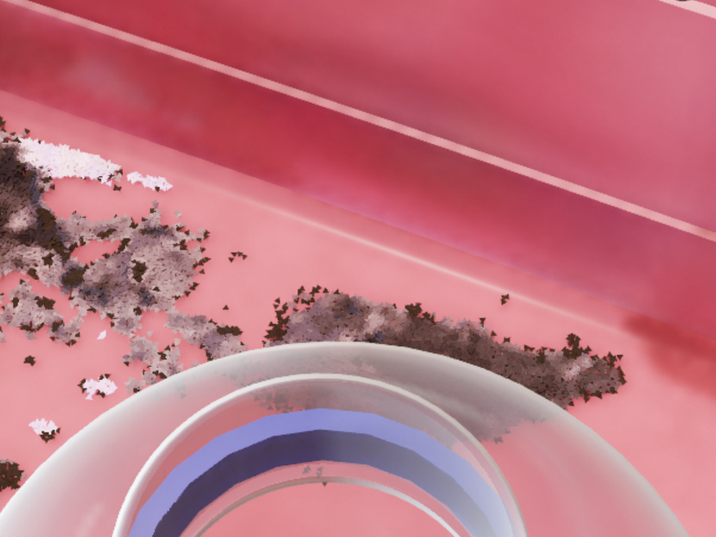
As far as I can tell, the surface at x=704, y=417 is 49.6 centimeters from the camera.
The direct distance between the surface at x=617, y=228 and the surface at x=337, y=74 works out to 10.0 centimeters.
The camera depth at the surface at x=285, y=255 is 52.2 centimeters.
From the viewpoint of this photo, the surface at x=473, y=22 is 41.8 centimeters away.
The distance of the surface at x=285, y=255 from the surface at x=151, y=107 is about 6.9 centimeters.
From the lens, the surface at x=151, y=107 is about 52.0 centimeters away.
